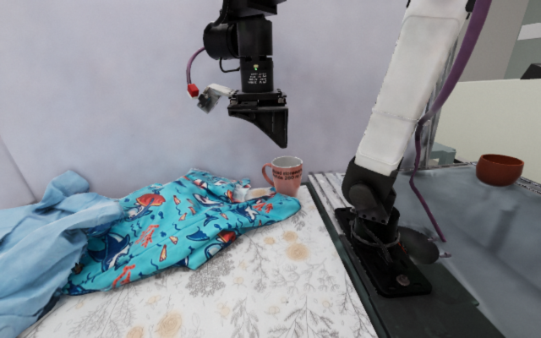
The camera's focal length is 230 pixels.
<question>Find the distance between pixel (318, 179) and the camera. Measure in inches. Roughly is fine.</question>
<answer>25 in</answer>
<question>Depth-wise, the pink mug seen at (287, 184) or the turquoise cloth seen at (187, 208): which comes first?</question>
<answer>The turquoise cloth</answer>
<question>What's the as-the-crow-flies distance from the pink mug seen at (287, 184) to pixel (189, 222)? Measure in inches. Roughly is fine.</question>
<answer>9 in</answer>
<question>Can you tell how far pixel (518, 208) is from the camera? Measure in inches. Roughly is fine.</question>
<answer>18 in</answer>
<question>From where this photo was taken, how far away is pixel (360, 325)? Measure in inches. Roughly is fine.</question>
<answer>11 in</answer>
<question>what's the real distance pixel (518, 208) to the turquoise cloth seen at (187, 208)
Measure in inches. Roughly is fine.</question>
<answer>26 in</answer>
